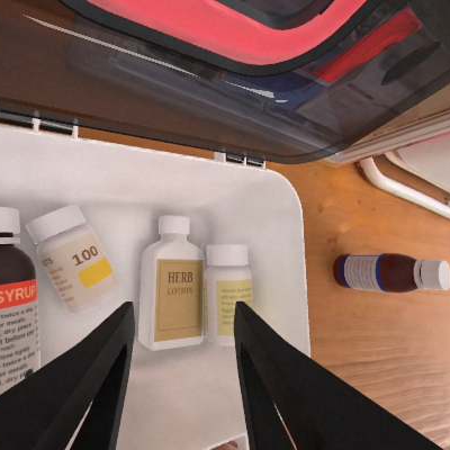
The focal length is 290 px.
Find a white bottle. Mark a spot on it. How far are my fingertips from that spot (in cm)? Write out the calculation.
Where the fingertips would meet: pixel (184, 314), depth ~ 11.3 cm
White bottle: pixel (174, 293), depth ~ 22.7 cm
Ahead = object depth - fingertip depth = 22.7 - 11.3 = 11.4 cm
Right of the fingertips ~ -1.4 cm
Down from the fingertips ~ 1.9 cm
Distance = sqrt(ahead**2 + right**2 + down**2) = sqrt(11.4**2 + (-1.4)**2 + 1.9**2) = 11.6 cm
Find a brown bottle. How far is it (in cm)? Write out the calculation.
Position in the image: (351, 268)
Edges: (392, 253), (392, 292)
Size in pixels = 292 - 253 = 39 px
Physical size ~ 4.3 cm
Depth = focal length * physical size / size in pixels = 290 * 4.3 / 39 = 32.0 cm
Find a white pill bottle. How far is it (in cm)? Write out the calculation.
Position in the image: (73, 262)
Edges: (49, 212), (98, 305)
Size in pixels = sqrt((98 - 49)**2 + (305 - 212)**2) = 105 px
Physical size ~ 6.8 cm
Depth = focal length * physical size / size in pixels = 290 * 6.8 / 105 = 18.8 cm
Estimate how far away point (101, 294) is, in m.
0.194
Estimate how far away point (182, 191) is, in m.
0.222
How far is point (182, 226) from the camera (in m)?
0.239
